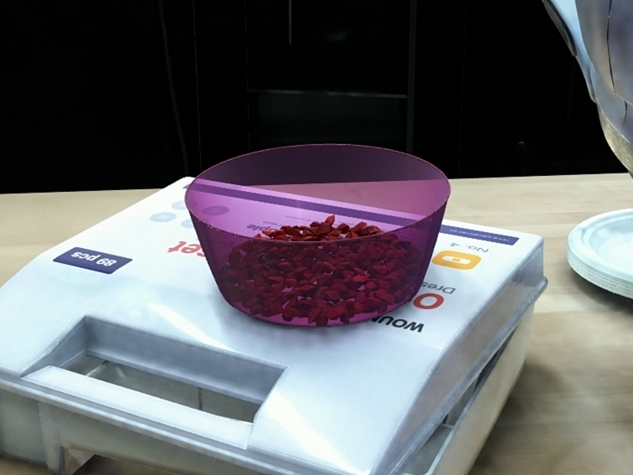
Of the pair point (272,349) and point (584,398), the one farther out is point (584,398).
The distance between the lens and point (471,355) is 471 millimeters.
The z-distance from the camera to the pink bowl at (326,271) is 440 millimeters.
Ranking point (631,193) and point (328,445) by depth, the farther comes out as point (631,193).
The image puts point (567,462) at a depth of 495 millimeters.
